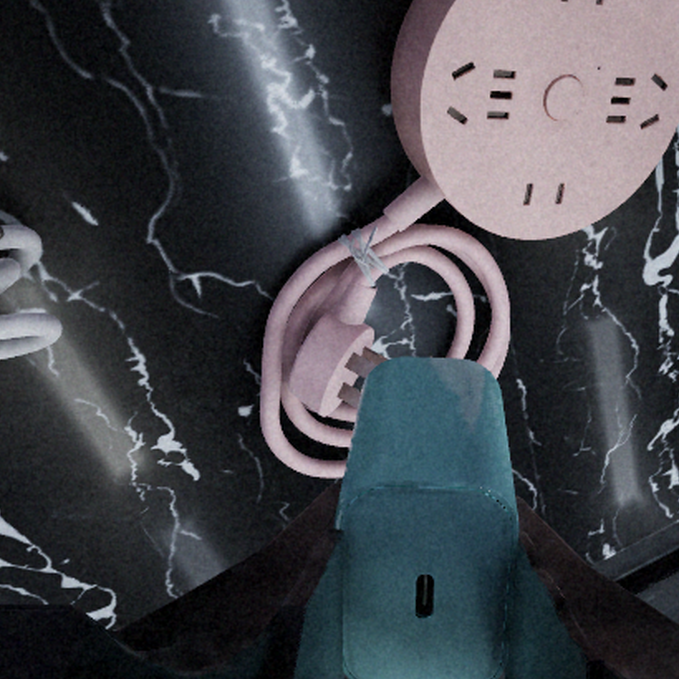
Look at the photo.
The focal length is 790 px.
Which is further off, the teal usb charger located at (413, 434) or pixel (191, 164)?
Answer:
pixel (191, 164)
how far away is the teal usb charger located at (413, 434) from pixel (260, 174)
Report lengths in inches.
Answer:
about 6.5 inches
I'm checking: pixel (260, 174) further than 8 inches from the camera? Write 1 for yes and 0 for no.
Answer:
1
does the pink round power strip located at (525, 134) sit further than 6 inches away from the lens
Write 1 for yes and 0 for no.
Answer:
1
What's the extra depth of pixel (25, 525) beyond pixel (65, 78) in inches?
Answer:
about 2.9 inches
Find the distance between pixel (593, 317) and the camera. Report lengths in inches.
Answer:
about 13.4 inches
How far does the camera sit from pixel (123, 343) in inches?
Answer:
about 11.3 inches
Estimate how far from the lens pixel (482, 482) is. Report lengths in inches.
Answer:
about 4.4 inches
